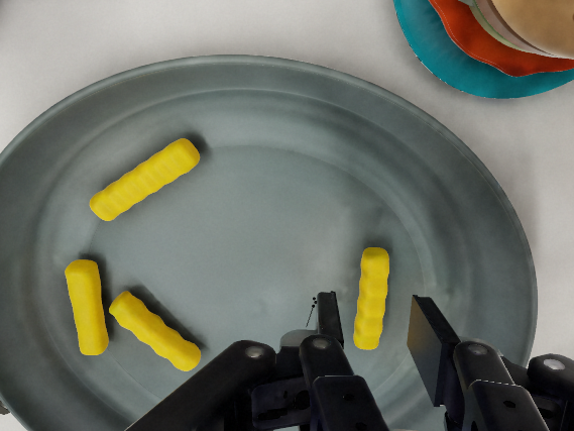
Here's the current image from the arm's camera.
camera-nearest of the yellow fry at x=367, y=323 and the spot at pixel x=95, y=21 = the spot at pixel x=95, y=21
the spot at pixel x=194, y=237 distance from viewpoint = 20.9cm
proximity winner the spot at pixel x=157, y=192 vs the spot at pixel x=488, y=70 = the spot at pixel x=488, y=70
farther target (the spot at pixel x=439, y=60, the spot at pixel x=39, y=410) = the spot at pixel x=39, y=410
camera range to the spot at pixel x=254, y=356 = 11.5cm
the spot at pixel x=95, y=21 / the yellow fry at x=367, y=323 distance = 17.5cm
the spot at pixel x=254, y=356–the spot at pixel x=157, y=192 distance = 10.9cm
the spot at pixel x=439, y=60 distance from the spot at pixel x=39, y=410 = 25.2cm
